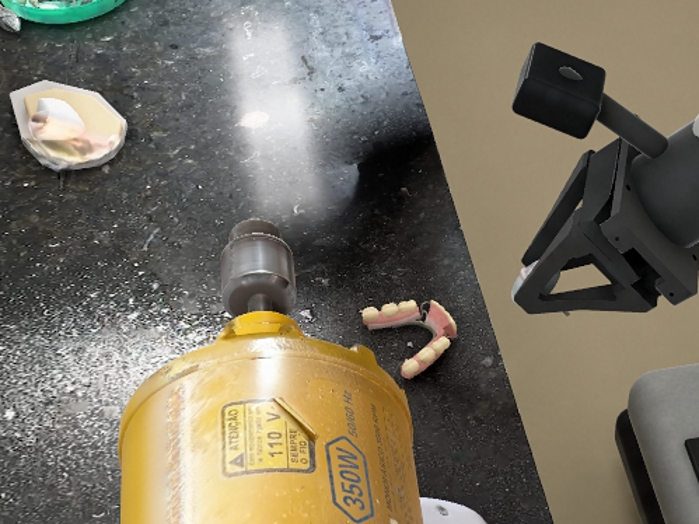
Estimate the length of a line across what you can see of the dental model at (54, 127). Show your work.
True size ≈ 6.9 cm
Opposite edges: (21, 137), (115, 111)
Size in the image = √((115 − 21)² + (137 − 111)²) = 98 px
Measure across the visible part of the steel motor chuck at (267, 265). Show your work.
True size ≈ 3.9 cm
Opposite edges: (219, 268), (294, 264)
Size in the image = √((294 − 219)² + (268 − 264)²) = 75 px
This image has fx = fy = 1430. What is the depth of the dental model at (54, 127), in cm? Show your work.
Depth = focal length × true size / size in the image = 1430 × 6.9 / 98 = 100.7 cm
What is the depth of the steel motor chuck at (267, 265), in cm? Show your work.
Depth = focal length × true size / size in the image = 1430 × 3.9 / 75 = 74.4 cm
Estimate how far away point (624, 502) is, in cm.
188.2
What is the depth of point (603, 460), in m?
1.93
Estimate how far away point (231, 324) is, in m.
0.73
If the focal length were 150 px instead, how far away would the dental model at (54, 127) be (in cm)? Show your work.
Depth = focal length × true size / size in the image = 150 × 6.9 / 98 = 10.6 cm
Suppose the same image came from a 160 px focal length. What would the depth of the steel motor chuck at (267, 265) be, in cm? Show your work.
Depth = focal length × true size / size in the image = 160 × 3.9 / 75 = 8.3 cm
